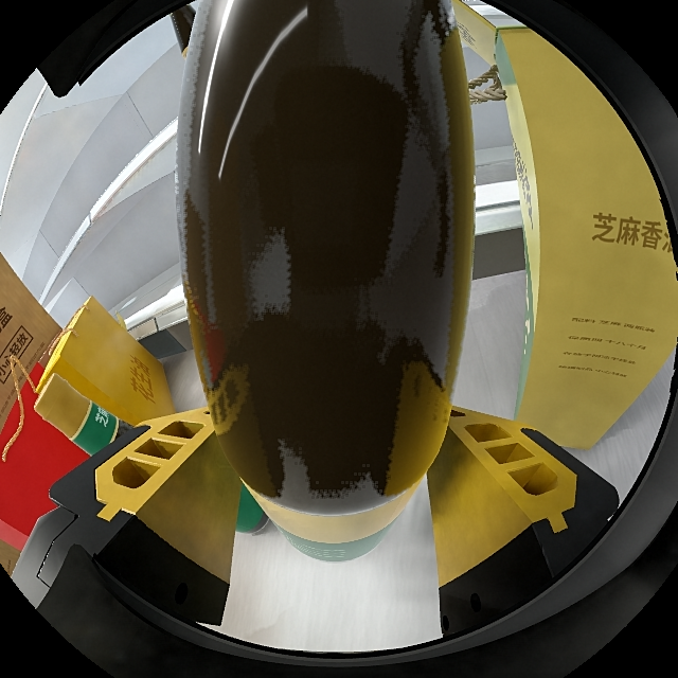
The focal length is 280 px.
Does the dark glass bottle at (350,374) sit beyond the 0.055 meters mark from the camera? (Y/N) N
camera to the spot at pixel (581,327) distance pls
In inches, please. Around 4.1 inches.
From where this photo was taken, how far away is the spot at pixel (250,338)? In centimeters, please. Estimated at 3.0 centimeters.
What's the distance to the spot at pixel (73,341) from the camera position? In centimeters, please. The camera is 27.2 centimeters from the spot at pixel (73,341).
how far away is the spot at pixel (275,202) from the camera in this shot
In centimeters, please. About 2.2 centimeters from the camera.
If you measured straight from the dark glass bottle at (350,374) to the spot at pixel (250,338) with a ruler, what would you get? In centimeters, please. My estimate is 1.2 centimeters.
